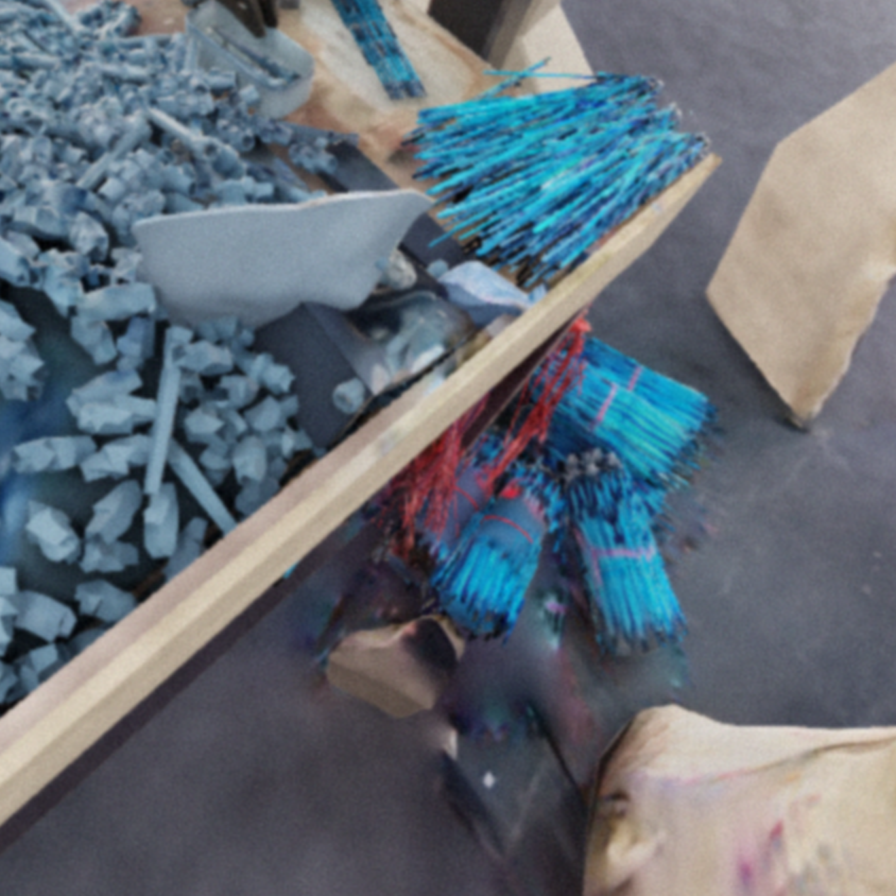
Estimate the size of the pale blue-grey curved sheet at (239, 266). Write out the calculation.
Actual size ≈ 15.0 cm
Opposite edges: (146, 278), (396, 248)
Size in pixels = √((396 - 146)² + (278 - 248)²) = 252 px
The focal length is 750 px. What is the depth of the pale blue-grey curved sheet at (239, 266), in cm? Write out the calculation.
Depth = focal length × actual size / size in pixels = 750 × 15.0 / 252 = 44.6 cm
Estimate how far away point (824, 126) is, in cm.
144.6
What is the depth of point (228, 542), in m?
0.409
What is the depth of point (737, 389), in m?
1.670
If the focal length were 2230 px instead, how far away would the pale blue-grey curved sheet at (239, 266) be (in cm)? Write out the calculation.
Depth = focal length × actual size / size in pixels = 2230 × 15.0 / 252 = 132.7 cm
